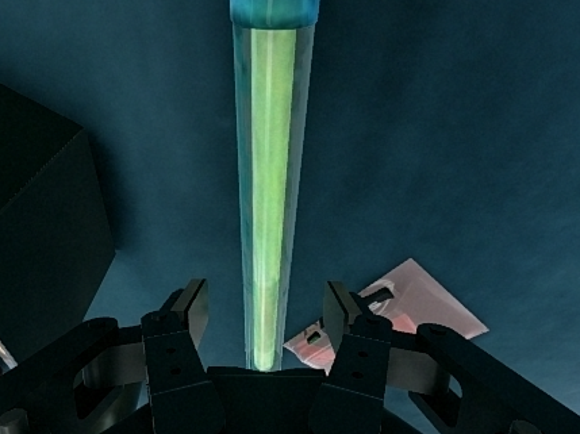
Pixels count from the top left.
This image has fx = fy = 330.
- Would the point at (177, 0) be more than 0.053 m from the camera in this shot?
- yes
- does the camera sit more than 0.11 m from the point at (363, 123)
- yes
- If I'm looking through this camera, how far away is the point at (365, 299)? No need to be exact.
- 0.24 m
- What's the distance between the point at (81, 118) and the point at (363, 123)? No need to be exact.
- 0.14 m
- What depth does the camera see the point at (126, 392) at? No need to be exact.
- 0.27 m
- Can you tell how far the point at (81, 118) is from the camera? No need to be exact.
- 0.16 m
